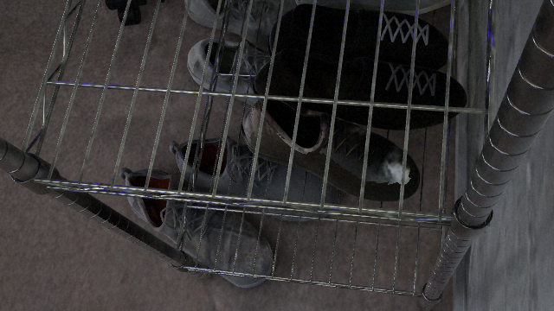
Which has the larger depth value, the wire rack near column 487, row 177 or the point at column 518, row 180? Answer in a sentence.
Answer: That would be the point at column 518, row 180.
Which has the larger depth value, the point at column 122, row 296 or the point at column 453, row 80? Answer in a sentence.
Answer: That would be the point at column 122, row 296.
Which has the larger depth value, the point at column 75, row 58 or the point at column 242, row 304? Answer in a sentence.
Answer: That would be the point at column 75, row 58.
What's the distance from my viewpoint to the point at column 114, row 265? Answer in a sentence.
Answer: I'd estimate 110.2 cm.
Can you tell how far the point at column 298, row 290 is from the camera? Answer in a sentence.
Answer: It's roughly 103.3 cm from the lens.
